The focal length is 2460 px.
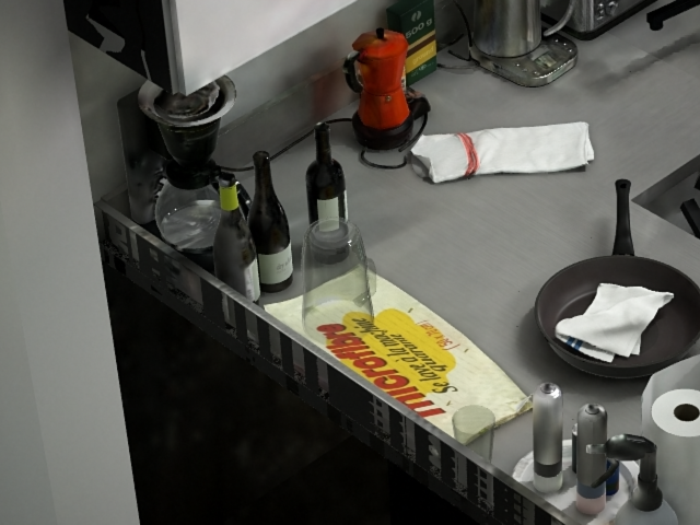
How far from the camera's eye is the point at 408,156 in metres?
4.951

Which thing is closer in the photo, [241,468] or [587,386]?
[587,386]

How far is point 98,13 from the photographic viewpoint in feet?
14.528

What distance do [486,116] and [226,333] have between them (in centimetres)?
82.1

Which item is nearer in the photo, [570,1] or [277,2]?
[277,2]

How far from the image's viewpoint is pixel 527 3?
5088 mm

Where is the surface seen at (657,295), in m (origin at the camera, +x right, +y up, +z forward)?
(0.560, -0.061, 4.489)

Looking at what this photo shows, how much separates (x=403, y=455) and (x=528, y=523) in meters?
0.317

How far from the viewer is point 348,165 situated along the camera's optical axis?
493.8 centimetres

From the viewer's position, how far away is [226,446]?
5364 millimetres

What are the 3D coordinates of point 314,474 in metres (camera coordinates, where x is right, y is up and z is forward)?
(-0.081, -0.479, 5.584)

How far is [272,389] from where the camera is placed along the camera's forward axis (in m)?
5.388

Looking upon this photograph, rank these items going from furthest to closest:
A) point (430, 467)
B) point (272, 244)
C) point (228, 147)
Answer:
point (228, 147) > point (272, 244) > point (430, 467)

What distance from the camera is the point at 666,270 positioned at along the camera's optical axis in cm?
455.5

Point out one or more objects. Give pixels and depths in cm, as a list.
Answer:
- white towel (433,152): 494.2 cm
- red moka pot (383,56): 484.2 cm
- dark wine bottle (327,194): 458.7 cm

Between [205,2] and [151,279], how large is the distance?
26.79 inches

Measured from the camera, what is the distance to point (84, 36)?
174.47 inches

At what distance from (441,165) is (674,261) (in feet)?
1.748
